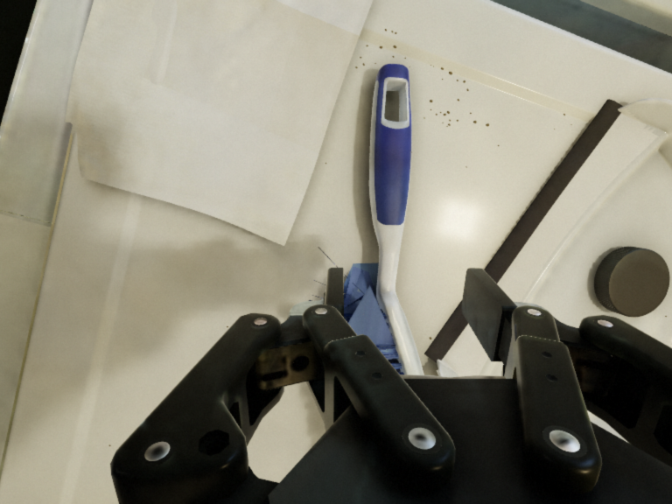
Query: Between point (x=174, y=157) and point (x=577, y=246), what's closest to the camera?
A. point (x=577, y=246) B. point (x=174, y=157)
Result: B
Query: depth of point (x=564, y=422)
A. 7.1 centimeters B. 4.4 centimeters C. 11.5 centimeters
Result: A
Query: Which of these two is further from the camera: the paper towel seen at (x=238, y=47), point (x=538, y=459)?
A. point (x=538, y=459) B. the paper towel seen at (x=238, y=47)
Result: B
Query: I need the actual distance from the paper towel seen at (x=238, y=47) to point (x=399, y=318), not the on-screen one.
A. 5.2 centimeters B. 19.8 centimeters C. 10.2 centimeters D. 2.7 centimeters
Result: B
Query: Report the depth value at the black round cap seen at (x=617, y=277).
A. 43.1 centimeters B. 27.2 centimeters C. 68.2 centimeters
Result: B
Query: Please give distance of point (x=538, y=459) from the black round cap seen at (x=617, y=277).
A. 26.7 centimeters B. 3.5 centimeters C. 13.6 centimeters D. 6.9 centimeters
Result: A
